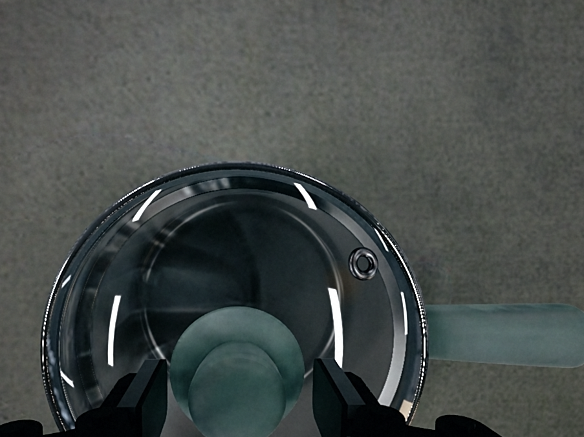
Input: The spot at <512, 219> closer than 20 inches to the fingertips?
Output: yep
Input: How far does the TCP still need to travel forward to reach the level of the spot at <453, 45> in inches?
Output: 5 inches
Input: How deep is the spot at <520, 90> relative to the fingertips, in the gripper's pointing direction in inches?
Output: 5 inches
Input: What left-right and up-down translation of the end effector aligns it with the spot at <520, 90>, leaving depth alone in inches?
Output: 7 inches right, then 5 inches up
Input: Tell me the up/down offset of the spot at <453, 45> relative to the end effector's line of sight in the wrist image. (Unit: inches)
Output: 6 inches up
Input: is the spot at <453, 45> more right than the gripper fingers
Output: yep
